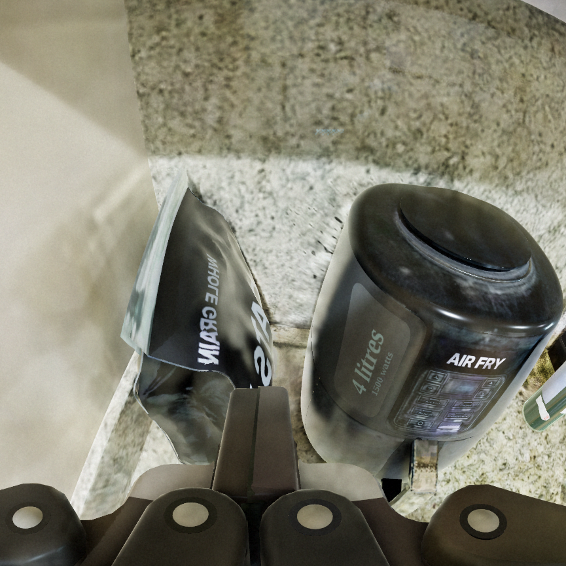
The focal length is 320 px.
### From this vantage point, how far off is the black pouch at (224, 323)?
11.6 inches

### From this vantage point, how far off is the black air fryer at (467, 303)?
7.9 inches

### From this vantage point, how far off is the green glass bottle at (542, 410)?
15.3 inches

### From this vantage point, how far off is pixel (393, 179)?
15.3 inches

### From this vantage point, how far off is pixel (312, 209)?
17.1 inches

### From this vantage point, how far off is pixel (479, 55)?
10.1 inches

